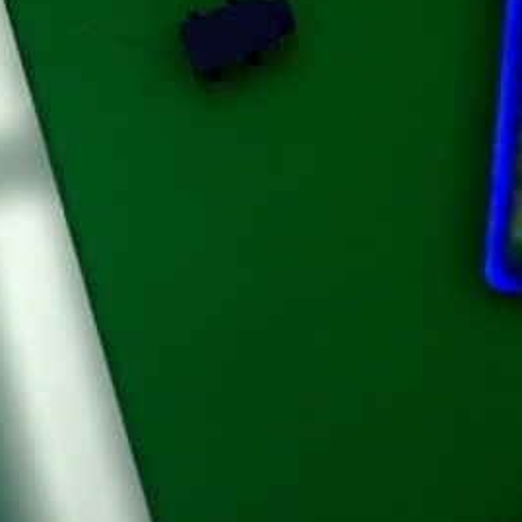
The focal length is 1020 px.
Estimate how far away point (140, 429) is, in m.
0.125
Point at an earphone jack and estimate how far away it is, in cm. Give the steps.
Location: (222, 37)
Edges: (186, 54), (292, 13)
Apparent span = √((292 − 186)² + (54 − 13)²) = 114 px
Real span ≈ 1.3 cm
Distance from the camera = focal length × real span / apparent span = 1020 × 1.3 / 114 = 11.6 cm
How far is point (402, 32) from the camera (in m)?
0.122
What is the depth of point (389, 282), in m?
0.123
